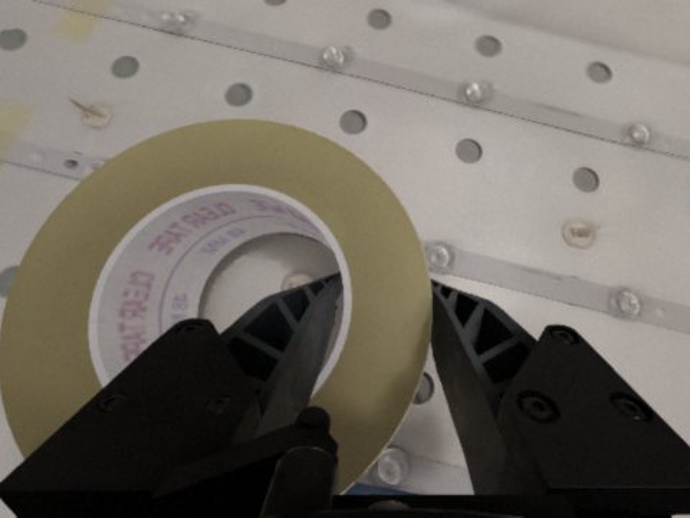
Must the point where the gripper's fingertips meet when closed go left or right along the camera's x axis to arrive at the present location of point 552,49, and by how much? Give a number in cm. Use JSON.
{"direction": "right", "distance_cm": 12.5}

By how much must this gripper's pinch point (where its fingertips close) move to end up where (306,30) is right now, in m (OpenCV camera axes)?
(-0.039, -0.161, 0.075)

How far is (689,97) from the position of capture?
0.491ft

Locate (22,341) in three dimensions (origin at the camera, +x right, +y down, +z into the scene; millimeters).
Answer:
(-94, 25, 104)

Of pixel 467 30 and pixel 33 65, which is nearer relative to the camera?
pixel 467 30

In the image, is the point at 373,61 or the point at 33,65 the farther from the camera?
the point at 33,65

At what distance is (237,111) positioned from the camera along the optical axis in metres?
0.192

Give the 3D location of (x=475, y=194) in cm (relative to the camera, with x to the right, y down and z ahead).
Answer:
(8.2, -3.9, 16.0)

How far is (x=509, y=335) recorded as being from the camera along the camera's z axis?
0.219 ft

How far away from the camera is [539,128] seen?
0.161 m

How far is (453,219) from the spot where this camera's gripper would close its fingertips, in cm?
7.0

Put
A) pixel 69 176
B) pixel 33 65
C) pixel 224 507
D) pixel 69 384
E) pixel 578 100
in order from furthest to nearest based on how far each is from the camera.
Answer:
pixel 33 65 > pixel 69 176 > pixel 578 100 > pixel 69 384 > pixel 224 507

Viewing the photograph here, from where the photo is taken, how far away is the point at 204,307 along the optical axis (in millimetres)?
170

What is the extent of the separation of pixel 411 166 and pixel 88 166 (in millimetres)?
186

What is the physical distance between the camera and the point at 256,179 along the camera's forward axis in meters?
0.105

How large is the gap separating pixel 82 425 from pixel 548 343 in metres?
0.077

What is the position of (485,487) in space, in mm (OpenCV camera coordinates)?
(27, 43, 49)

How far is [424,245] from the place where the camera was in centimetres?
15.8

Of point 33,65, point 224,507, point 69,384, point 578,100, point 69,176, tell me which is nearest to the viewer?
point 224,507

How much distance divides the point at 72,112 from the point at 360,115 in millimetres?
176

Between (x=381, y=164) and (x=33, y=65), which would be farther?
(x=33, y=65)

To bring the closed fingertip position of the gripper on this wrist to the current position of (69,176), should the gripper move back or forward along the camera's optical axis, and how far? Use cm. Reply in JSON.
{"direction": "forward", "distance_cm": 7.6}

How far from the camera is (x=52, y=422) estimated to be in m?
0.098

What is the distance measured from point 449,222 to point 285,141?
10.1 cm

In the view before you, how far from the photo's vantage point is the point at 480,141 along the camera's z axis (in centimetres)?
16.6

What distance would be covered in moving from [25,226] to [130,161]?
0.132 m

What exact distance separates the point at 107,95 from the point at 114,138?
31 millimetres
